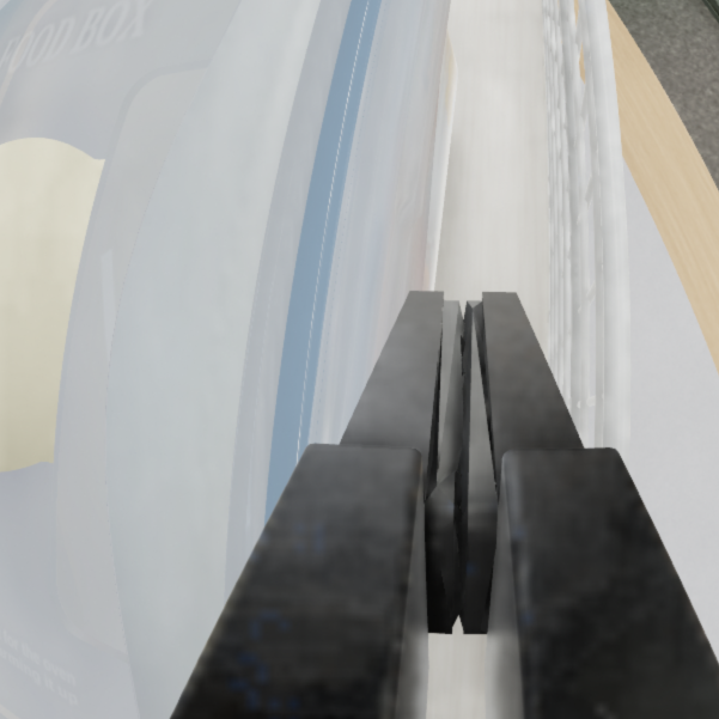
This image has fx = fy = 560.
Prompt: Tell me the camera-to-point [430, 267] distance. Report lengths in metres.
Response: Seen from the camera, point [430, 267] lies at a depth of 0.115 meters.

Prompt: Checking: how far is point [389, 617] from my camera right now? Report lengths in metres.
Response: In camera coordinates, point [389, 617] has a depth of 0.023 meters.

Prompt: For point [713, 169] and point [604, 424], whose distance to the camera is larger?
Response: Between point [713, 169] and point [604, 424], the one lying at greater depth is point [713, 169].

